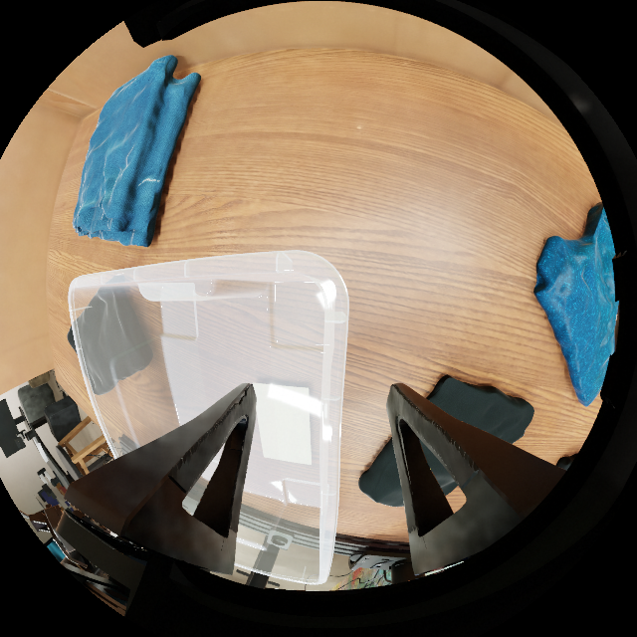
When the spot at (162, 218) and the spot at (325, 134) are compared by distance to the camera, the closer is the spot at (325, 134).
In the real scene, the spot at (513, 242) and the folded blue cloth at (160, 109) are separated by 482 millimetres, point to point.
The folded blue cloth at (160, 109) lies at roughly 203 millimetres from the camera.
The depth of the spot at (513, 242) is 201 millimetres.
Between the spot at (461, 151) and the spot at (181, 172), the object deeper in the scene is the spot at (181, 172).
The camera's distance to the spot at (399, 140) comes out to 204 millimetres.
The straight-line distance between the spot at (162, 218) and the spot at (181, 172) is 67 millimetres.
